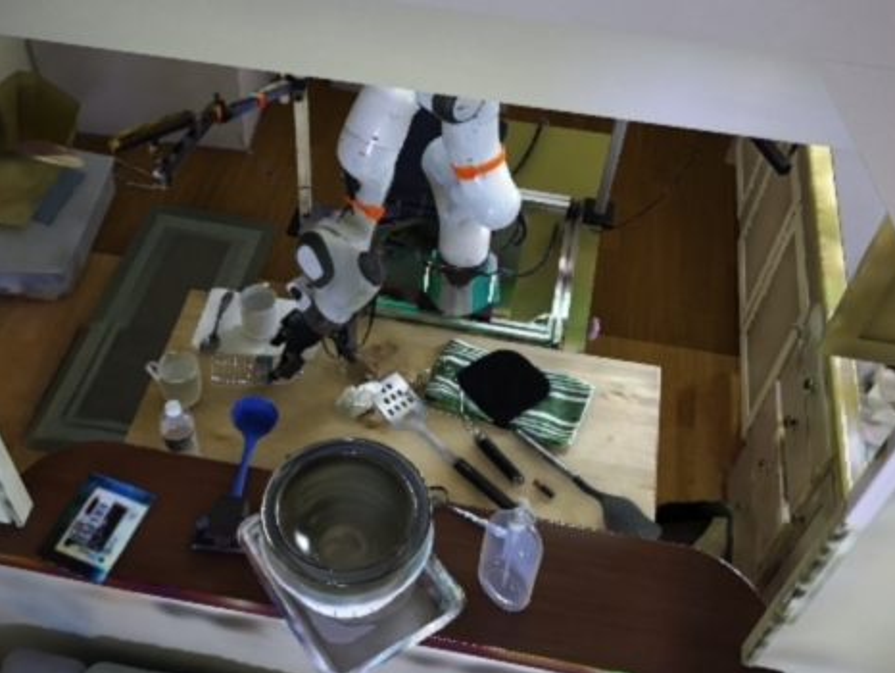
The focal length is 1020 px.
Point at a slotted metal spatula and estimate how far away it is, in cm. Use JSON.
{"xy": [448, 456], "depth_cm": 203.6}
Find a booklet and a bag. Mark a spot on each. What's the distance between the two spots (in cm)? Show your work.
Booklet: at (121, 504), depth ~ 176.1 cm
Bag: at (39, 145), depth ~ 324.7 cm
Gap across the image ~ 117.5 cm
Depth gap = 324.7 - 176.1 = 148.6 cm
Distance = sqrt(gap across the image**2 + depth gap**2) = sqrt(117.5**2 + 148.6**2) = 189.4 cm
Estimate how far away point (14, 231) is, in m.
3.53
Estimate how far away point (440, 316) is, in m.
2.33
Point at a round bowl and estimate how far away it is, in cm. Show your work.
Location: (348, 529)
Edge pixels: (282, 484), (405, 546)
Apparent size = sqrt((405 - 282)**2 + (546 - 484)**2) = 138 px
True size ~ 21.4 cm
Distance = focal length * true size / apparent size = 1020 * 21.4 / 138 = 158.2 cm
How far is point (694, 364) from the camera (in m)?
3.42
